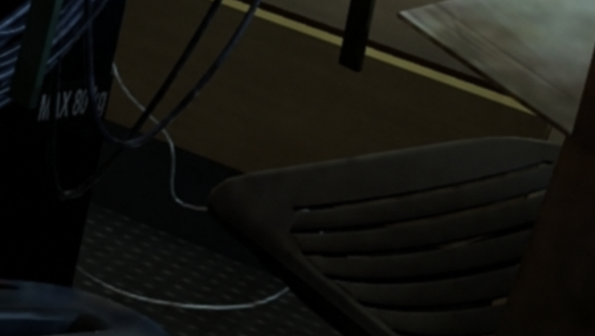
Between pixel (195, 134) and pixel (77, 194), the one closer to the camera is pixel (77, 194).
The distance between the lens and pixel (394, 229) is 3 feet.
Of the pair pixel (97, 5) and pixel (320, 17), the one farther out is pixel (320, 17).
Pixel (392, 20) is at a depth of 6 feet.
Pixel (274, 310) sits 6 feet from the camera.
